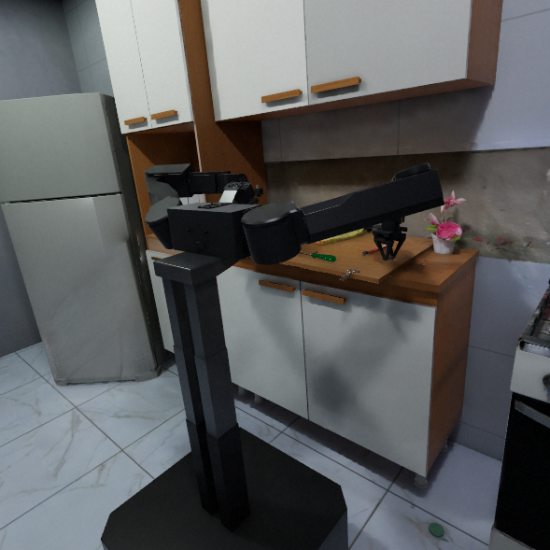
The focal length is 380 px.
Please report the distance between the lens and the counter door at pixel (347,376).
A) 2.9 meters B) 1.5 meters C) 0.7 meters
B)
Is the spot at pixel (298,63) in front of the spot at pixel (72,158), as seen from the camera?
A) Yes B) No
A)
Tell me if the flower pot at pixel (446,243) is nearer to the camera than 3 meters.
A) Yes B) No
A)
Compute the depth of the spot at pixel (446,32) in camera coordinates.
A) 0.4 meters B) 0.6 meters C) 1.0 meters D) 1.7 meters
C)
Where along the depth axis is the spot at pixel (290,444), counting from the camera?
A) 7.1 meters B) 2.8 meters C) 1.8 meters D) 4.5 meters
C)
Check: the spot at pixel (414,382) nearer than 2.2 meters to camera?
A) No B) Yes
B)
Estimate the distance that separates the flower pot at pixel (446,243) and the spot at pixel (33,445).
A) 2.2 meters B) 3.3 meters C) 7.9 meters D) 5.1 meters
A)
